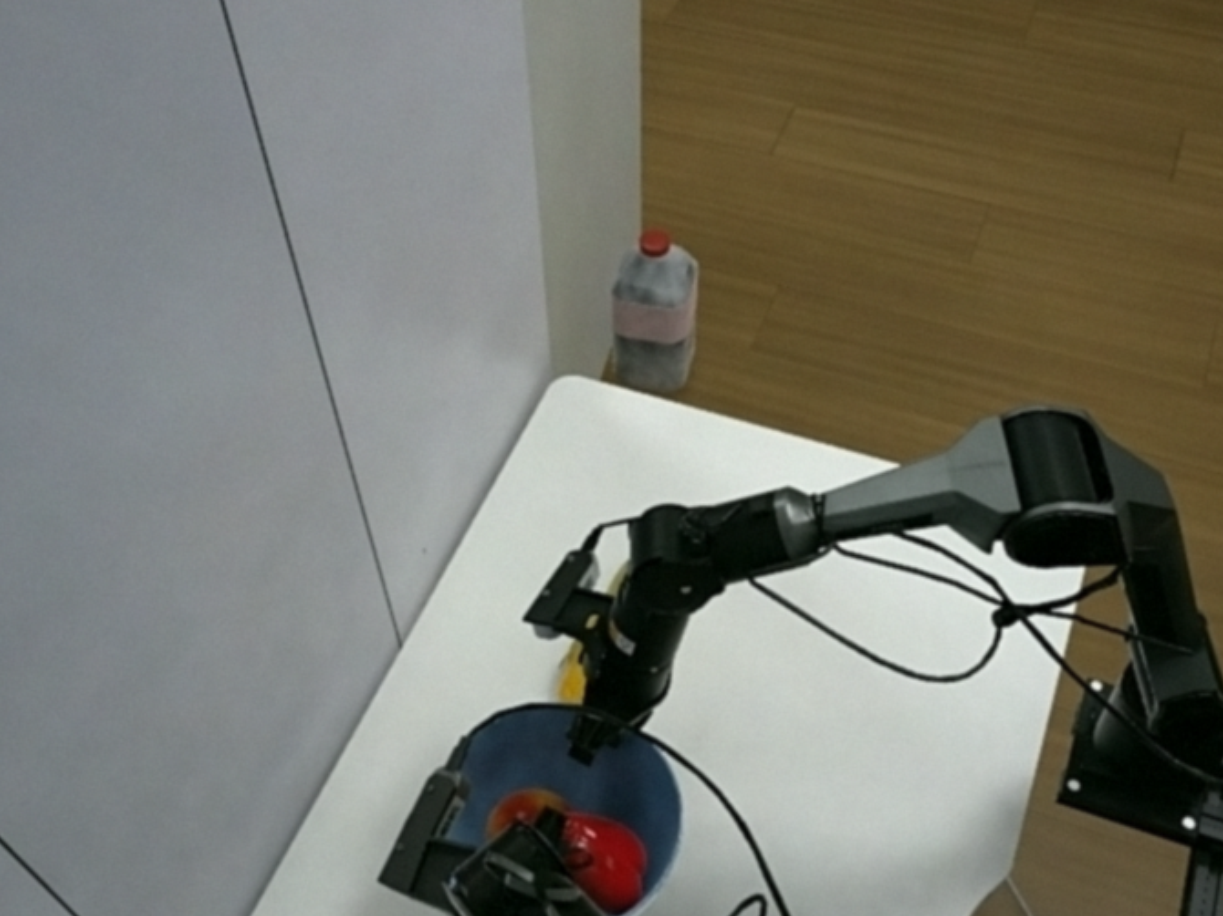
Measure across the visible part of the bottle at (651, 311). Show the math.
True size ≈ 15.1 cm
Endpoints: (611, 311), (695, 311)
Size in pixels = 695 - 611 = 84 px
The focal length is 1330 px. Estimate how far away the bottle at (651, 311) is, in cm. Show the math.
Depth = focal length * true size / size in pixels = 1330 * 15.1 / 84 = 239.1 cm
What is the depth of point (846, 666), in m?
1.278
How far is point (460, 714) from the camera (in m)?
1.270
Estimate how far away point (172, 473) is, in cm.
85.2
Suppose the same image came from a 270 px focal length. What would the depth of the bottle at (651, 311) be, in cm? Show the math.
Depth = focal length * true size / size in pixels = 270 * 15.1 / 84 = 48.5 cm
